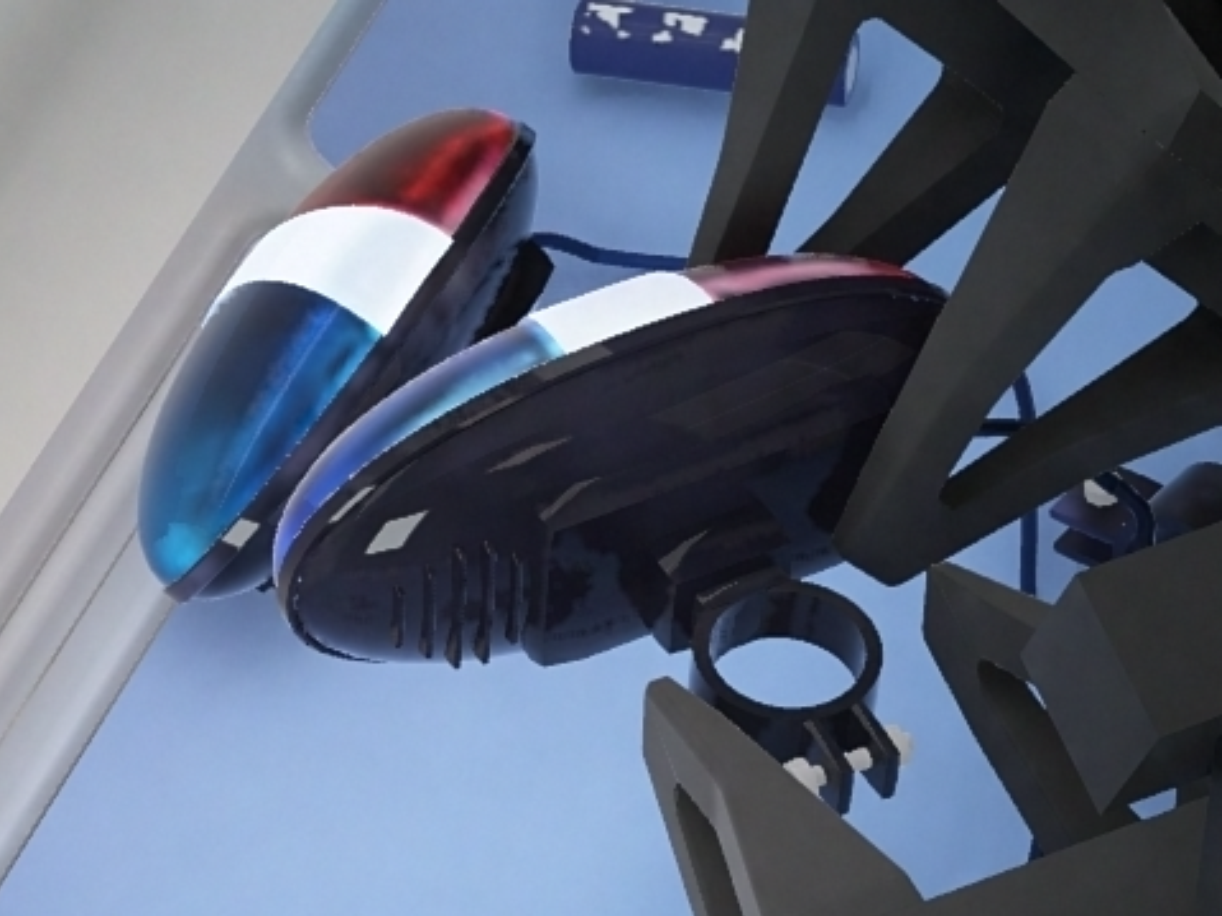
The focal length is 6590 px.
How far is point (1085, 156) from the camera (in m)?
0.886
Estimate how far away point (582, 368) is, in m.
0.906
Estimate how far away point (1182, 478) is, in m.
1.048
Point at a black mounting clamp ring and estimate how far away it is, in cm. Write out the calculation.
Pixel: (779, 608)
Edge pixels: (706, 591), (910, 761)
Span in the image = sqrt((910 - 706)^2 + (761 - 591)^2) = 266 px
True span ≈ 3.8 cm
Distance from the camera = focal length * true span / span in the image = 6590 * 3.8 / 266 = 94.1 cm
